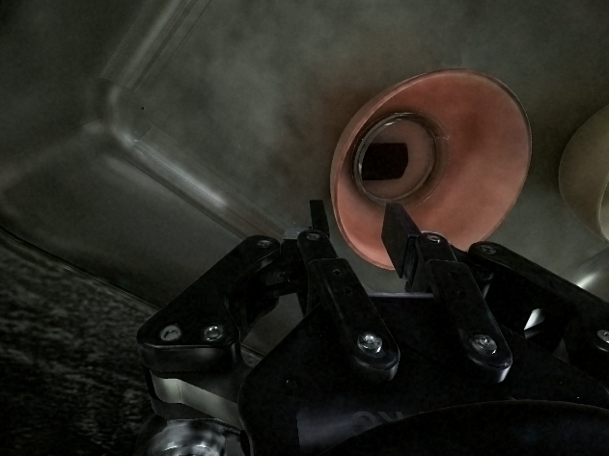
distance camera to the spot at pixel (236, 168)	10.9in
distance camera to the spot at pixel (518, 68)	11.3in
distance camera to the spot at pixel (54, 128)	6.9in
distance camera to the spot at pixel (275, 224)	12.0in
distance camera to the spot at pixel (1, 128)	5.4in
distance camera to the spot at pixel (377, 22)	9.8in
